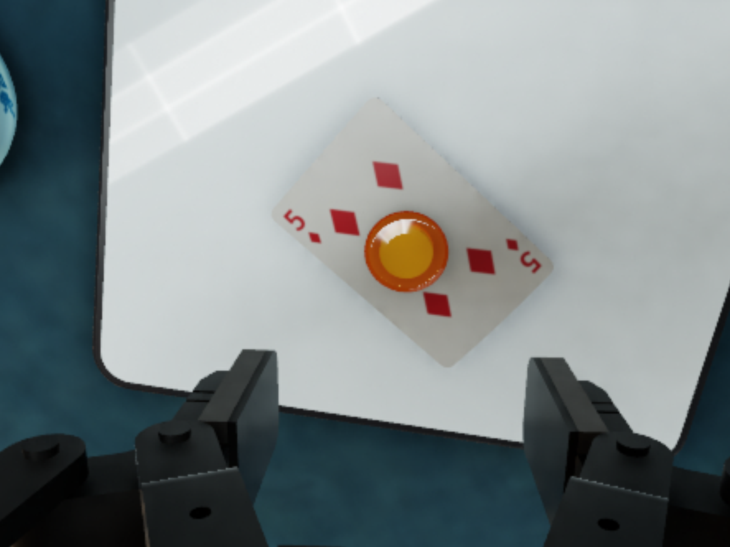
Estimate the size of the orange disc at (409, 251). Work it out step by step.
Real span ≈ 2.8 cm
Edge pixels: (364, 251), (448, 251)
Span in the image = 448 - 364 = 84 px
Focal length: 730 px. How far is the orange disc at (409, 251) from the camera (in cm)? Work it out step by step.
Depth = focal length · real span / span in the image = 730 · 2.8 / 84 = 24.3 cm
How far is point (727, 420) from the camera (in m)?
0.282
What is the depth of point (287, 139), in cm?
24.8
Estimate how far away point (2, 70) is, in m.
0.233
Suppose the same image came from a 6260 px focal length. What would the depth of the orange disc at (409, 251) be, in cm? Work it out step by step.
Depth = focal length · real span / span in the image = 6260 · 2.8 / 84 = 208.7 cm
